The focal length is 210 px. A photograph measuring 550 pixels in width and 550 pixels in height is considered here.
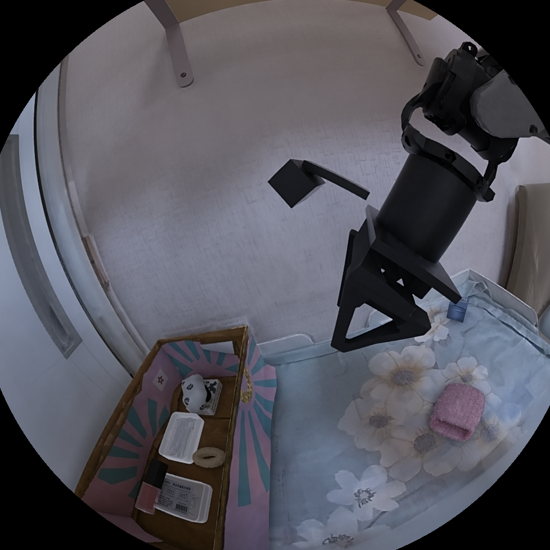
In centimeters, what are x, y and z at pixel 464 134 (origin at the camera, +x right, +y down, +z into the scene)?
(12.6, -9.3, 7.4)

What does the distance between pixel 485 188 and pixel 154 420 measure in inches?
17.10

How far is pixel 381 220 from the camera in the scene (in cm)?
12.1

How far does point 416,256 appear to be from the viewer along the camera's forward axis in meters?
0.10

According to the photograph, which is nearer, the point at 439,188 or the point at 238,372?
the point at 439,188

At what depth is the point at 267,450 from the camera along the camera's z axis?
0.610 feet

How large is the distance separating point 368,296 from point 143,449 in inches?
13.19

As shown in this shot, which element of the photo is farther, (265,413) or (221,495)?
(265,413)

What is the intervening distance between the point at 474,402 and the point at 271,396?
0.27 metres

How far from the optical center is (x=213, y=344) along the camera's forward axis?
0.29 meters

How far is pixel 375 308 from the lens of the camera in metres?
0.12

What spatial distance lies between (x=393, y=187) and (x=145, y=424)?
1.277ft

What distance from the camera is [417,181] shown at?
93 millimetres

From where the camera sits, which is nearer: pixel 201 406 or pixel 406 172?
pixel 406 172

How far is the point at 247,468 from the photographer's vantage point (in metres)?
0.14

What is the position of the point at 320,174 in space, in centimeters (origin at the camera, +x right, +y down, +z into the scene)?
(3.0, -6.5, 12.2)

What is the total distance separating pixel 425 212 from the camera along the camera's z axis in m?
0.09
